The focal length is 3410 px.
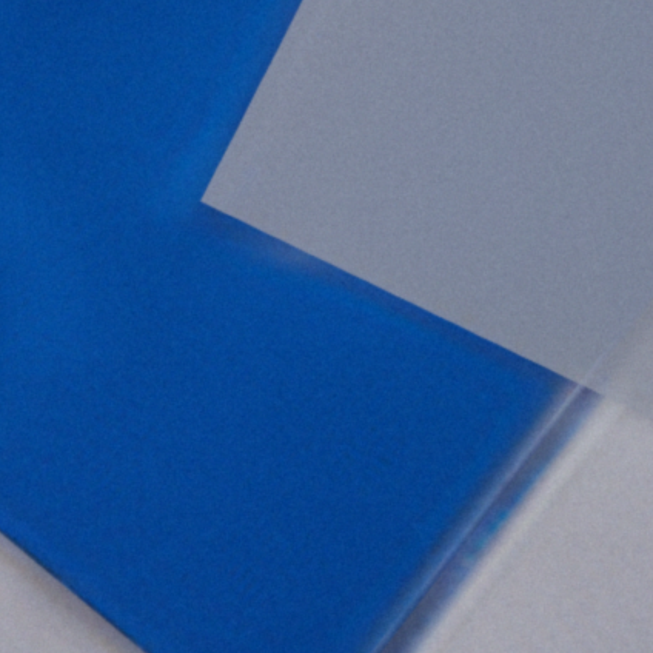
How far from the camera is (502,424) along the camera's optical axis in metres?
0.31

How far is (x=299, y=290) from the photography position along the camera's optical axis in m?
0.32

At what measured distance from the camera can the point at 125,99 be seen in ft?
1.09

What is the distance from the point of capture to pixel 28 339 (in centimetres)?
32.5

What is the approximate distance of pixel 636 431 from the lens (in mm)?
313

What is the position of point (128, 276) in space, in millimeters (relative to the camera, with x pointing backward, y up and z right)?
(-326, 5, -19)

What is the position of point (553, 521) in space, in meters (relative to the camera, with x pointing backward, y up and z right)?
(-0.311, -0.018, 0.021)

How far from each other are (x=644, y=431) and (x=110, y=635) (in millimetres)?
52

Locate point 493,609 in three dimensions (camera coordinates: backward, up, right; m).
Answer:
(-0.309, -0.025, 0.015)

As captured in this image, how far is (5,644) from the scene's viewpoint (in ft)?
1.03

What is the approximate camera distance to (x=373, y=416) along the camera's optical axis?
0.32 m

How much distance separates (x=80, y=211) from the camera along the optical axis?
1.081 feet

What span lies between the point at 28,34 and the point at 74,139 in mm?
13

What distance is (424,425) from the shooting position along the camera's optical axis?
0.32 meters
